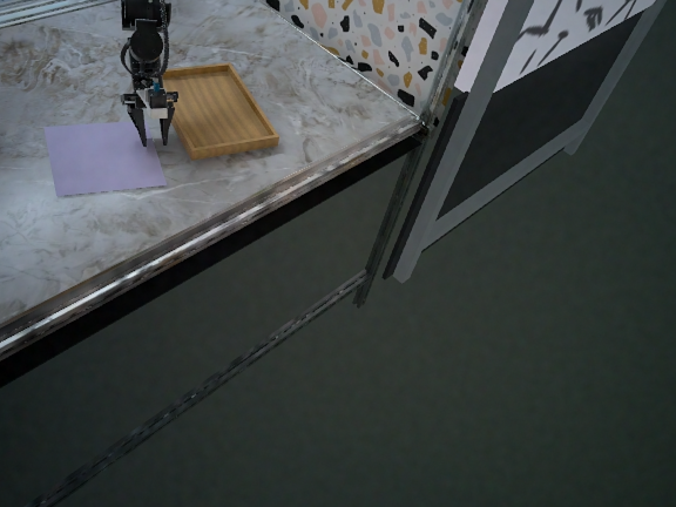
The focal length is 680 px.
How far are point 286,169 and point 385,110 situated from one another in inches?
13.69

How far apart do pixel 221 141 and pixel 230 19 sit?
49.5 cm

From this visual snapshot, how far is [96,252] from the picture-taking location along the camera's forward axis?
1.158 meters

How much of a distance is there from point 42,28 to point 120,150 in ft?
1.447

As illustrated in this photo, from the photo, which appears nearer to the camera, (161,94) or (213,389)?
(161,94)

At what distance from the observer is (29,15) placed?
5.156 feet

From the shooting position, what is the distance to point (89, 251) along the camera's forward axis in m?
1.157

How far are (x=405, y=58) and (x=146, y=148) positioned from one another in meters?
0.680

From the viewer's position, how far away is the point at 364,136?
60.20 inches

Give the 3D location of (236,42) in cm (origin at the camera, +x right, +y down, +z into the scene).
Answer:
(-24.9, -51.7, 166.9)

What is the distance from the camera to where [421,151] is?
5.701 ft

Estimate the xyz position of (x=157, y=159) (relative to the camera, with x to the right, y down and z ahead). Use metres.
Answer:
(-0.353, -0.185, 1.337)

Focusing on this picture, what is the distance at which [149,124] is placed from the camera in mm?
1402

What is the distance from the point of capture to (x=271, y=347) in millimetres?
1854

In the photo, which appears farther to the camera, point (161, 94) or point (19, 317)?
point (161, 94)

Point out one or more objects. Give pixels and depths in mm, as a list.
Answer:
- wooden tray (209, 149): 1359 mm

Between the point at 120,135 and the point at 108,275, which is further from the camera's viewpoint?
the point at 120,135

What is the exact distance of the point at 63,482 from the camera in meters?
1.487
